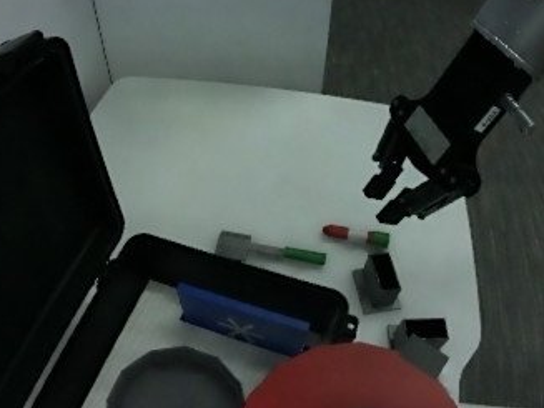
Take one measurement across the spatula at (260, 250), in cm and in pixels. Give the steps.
Actual size ≈ 12.8 cm
Edges: (218, 242), (324, 263)
Size in pixels = sqrt((324 - 218)^2 + (263 - 242)^2) = 108 px
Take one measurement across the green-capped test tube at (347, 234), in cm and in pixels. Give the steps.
Actual size ≈ 8.3 cm
Edges: (323, 230), (389, 241)
Size in pixels = sqrt((389 - 323)^2 + (241 - 230)^2) = 67 px
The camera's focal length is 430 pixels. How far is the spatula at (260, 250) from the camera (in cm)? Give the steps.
Distance = focal length * actual size / size in pixels = 430 * 12.8 / 108 = 51.0 cm
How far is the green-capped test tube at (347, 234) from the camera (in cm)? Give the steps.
Distance = focal length * actual size / size in pixels = 430 * 8.3 / 67 = 53.3 cm
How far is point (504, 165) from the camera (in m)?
1.67
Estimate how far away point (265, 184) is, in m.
0.59
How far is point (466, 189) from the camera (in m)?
0.25
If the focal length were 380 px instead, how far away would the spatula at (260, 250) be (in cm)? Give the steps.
Distance = focal length * actual size / size in pixels = 380 * 12.8 / 108 = 45.0 cm
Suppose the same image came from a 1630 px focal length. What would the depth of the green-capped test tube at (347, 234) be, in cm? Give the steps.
Distance = focal length * actual size / size in pixels = 1630 * 8.3 / 67 = 201.9 cm
